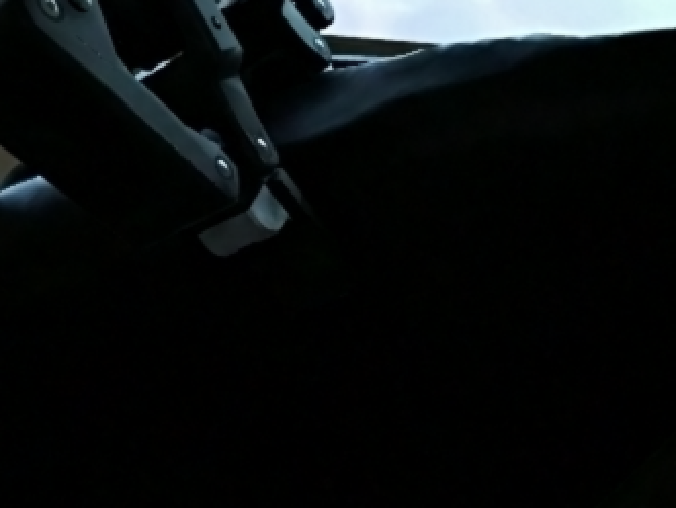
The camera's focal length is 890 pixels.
What's the depth to point (554,80)?
20.4 cm
Based on this photo, what's the distance between point (46,25) and point (238,402)?
12.2 cm
What is the distance between the camera and point (474,56)?
21.7 cm
Could you estimate how far point (46,25) is from the camera?
15.5 cm
Which sits in front relative to the camera, point (590,101) or point (238,402)?
point (590,101)
